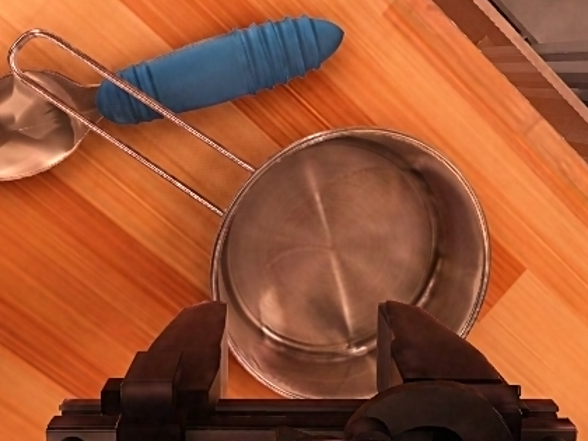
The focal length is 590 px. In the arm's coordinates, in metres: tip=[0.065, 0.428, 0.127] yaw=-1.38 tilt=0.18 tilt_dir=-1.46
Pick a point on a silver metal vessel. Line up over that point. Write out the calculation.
Silver metal vessel: pixel (419, 240)
Spot straight below the gripper: (258, 258)
Error right in the picture ≈ 0.065 m
Error up in the picture ≈ 0.004 m
Picture right, in the arm's axes = (cos(yaw), sin(yaw)) = (cos(-1.38), sin(-1.38)) = (0.190, -0.982)
Picture up, in the arm's axes = (-sin(yaw), cos(yaw)) = (0.982, 0.190)
Move = error right * picture right + error up * picture up = 0.065 * (0.190, -0.982) + 0.004 * (0.982, 0.190) = (0.016, -0.063) m
New position = tip + move = (0.065, 0.428) + (0.016, -0.063) = (0.081, 0.365) m
Length of the move = sqrt(0.016^2 + (-0.063)^2) = 0.065 m
Lined up before moving (within 0.02 m)? 0.065 >= 0.02, so no
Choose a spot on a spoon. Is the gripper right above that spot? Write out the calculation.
Spoon: pixel (262, 62)
Spot straight below the gripper: (258, 258)
Error right in the picture ≈ -0.001 m
Error up in the picture ≈ 0.074 m
Picture right, in the arm's axes = (cos(yaw), sin(yaw)) = (cos(-1.38), sin(-1.38)) = (0.190, -0.982)
Picture up, in the arm's axes = (-sin(yaw), cos(yaw)) = (0.982, 0.190)
Move = error right * picture right + error up * picture up = -0.001 * (0.190, -0.982) + 0.074 * (0.982, 0.190) = (0.072, 0.015) m
New position = tip + move = (0.065, 0.428) + (0.072, 0.015) = (0.137, 0.443) m
Length of the move = sqrt(0.072^2 + 0.015^2) = 0.074 m
Lined up (within 0.02 m)? 0.074 >= 0.02, so no
